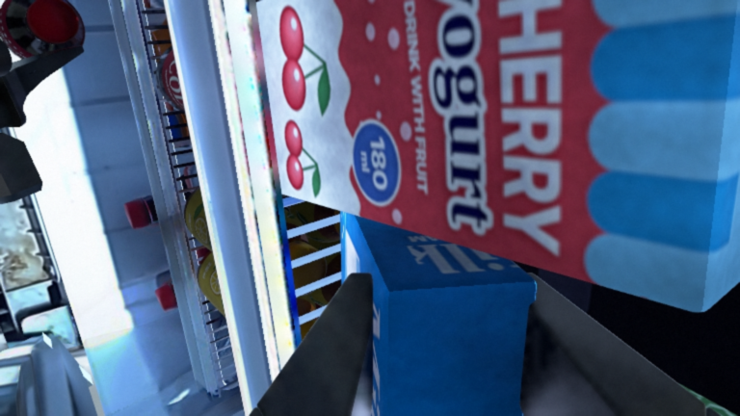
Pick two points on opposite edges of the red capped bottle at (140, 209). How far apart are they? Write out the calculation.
Physical size ~ 3.0 cm
Endpoints: (137, 199), (145, 226)
Size in pixels = sqrt((145 - 137)**2 + (226 - 199)**2) = 28 px
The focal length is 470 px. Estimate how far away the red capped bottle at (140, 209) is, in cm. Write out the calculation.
Distance = focal length * physical size / size in pixels = 470 * 3.0 / 28 = 50.4 cm
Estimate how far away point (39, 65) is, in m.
0.29
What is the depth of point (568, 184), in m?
0.06
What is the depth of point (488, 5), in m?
0.06
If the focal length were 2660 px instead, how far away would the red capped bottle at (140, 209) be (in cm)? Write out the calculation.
Distance = focal length * physical size / size in pixels = 2660 * 3.0 / 28 = 285.0 cm
